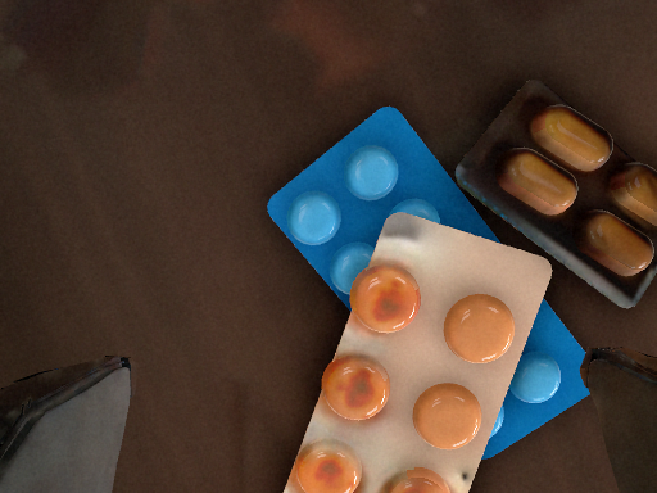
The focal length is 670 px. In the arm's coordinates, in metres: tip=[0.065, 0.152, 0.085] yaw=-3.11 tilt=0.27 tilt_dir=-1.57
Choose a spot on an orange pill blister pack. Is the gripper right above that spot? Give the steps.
Orange pill blister pack: pixel (399, 360)
Spot straight below the gripper: (341, 266)
Gap right in the picture ~ 0.014 m
Gap up in the picture ~ -0.023 m
Picture right, in the arm's axes = (cos(yaw), sin(yaw)) = (cos(-3.11), sin(-3.11)) = (-1.000, -0.032)
Picture up, in the arm's axes = (-sin(yaw), cos(yaw)) = (0.032, -1.000)
Move = gap right * picture right + gap up * picture up = 0.014 * (-1.000, -0.032) + (-0.023) * (0.032, -1.000) = (-0.015, 0.023) m
Goal = tip + move = (0.065, 0.152) + (-0.015, 0.023) = (0.050, 0.175) m
Length of the move = sqrt((-0.015)**2 + 0.023**2) = 0.027 m
Lined up (within 0.02 m)? 0.027 >= 0.02, so no
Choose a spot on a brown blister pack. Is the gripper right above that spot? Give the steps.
Brown blister pack: pixel (615, 199)
Spot straight below the gripper: (341, 266)
Gap right in the picture ~ 0.067 m
Gap up in the picture ~ 0.017 m
Picture right, in the arm's axes = (cos(yaw), sin(yaw)) = (cos(-3.11), sin(-3.11)) = (-1.000, -0.032)
Picture up, in the arm's axes = (-sin(yaw), cos(yaw)) = (0.032, -1.000)
Move = gap right * picture right + gap up * picture up = 0.067 * (-1.000, -0.032) + 0.017 * (0.032, -1.000) = (-0.066, -0.019) m
Goal = tip + move = (0.065, 0.152) + (-0.066, -0.019) = (-0.001, 0.133) m
Length of the move = sqrt((-0.066)**2 + (-0.019)**2) = 0.069 m
Lined up (within 0.02 m)? 0.069 >= 0.02, so no
